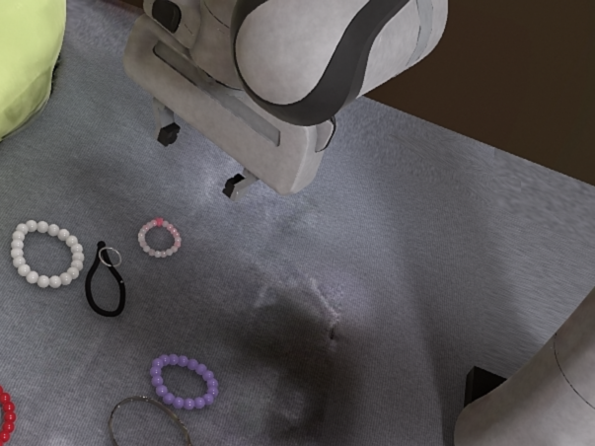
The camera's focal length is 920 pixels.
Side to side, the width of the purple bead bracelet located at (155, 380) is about 2 in.
